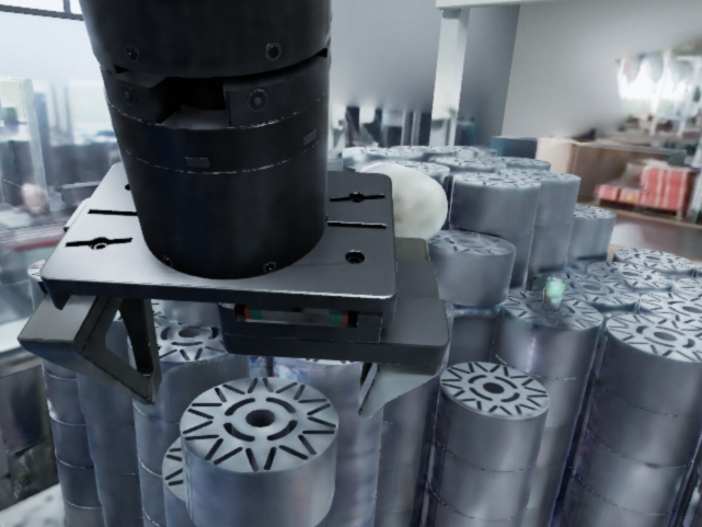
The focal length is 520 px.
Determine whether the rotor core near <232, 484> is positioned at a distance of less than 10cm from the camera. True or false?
False
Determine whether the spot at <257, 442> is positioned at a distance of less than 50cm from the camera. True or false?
True
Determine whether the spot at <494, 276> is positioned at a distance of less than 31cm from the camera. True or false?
False
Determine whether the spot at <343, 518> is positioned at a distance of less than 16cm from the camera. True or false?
False
